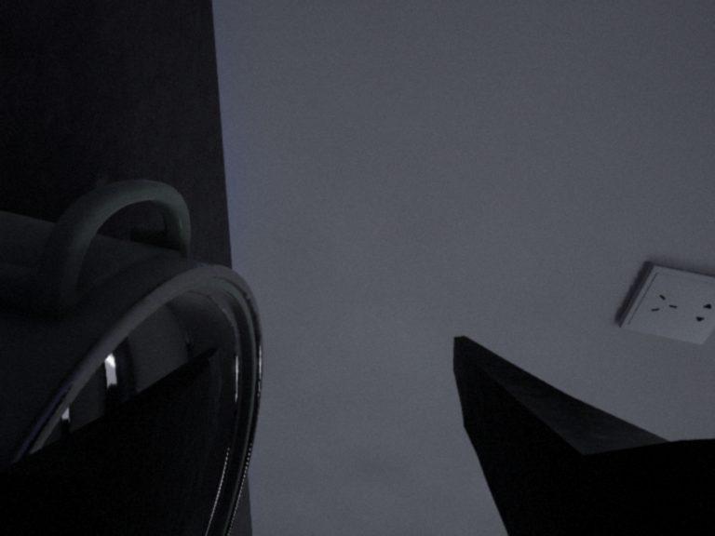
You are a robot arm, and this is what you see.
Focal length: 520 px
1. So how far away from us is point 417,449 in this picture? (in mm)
Approximately 780 millimeters.
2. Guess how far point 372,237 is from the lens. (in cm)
It's roughly 57.7 centimeters from the lens.
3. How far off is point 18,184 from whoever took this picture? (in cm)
About 27.8 centimeters from the camera.
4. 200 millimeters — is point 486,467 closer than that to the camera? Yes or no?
yes
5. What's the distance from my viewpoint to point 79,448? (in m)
That's 0.084 meters.
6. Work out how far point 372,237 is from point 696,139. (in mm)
Around 311 millimeters.
